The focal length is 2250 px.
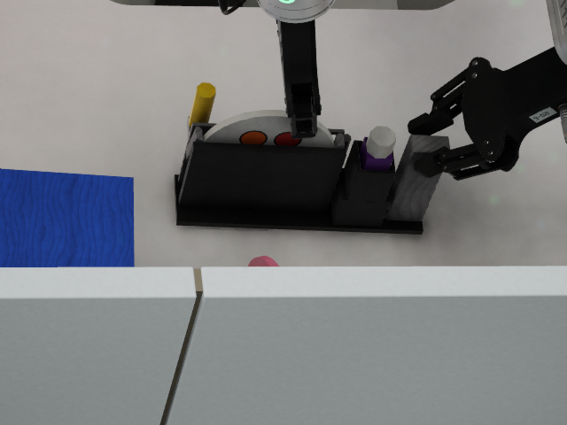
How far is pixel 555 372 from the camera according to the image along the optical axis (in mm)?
1206

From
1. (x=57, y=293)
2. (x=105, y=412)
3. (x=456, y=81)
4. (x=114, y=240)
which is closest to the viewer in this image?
(x=57, y=293)

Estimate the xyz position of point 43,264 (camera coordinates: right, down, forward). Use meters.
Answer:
(-0.165, 0.036, 1.548)

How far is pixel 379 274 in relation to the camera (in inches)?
44.22

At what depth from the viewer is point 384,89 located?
6.007 ft

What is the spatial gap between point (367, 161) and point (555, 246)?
0.627 feet

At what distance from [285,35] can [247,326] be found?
45.1cm

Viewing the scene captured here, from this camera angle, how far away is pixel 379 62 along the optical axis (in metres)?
1.85

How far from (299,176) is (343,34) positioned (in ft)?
0.65

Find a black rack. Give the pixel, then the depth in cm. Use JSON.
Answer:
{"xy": [217, 181], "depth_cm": 170.0}

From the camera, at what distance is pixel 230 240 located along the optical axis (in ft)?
5.65

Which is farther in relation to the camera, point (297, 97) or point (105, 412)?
point (297, 97)

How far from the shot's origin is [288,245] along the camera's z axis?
1729 millimetres

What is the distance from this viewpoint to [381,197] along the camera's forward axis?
1.71 metres

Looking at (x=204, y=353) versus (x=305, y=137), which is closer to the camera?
(x=204, y=353)

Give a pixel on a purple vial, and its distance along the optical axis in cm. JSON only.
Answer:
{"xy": [370, 150], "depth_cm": 167.5}

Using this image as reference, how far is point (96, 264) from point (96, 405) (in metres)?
0.39

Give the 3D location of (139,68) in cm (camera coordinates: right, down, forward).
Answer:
(-11.5, -11.5, 179.8)

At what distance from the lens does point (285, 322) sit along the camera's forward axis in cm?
112.7
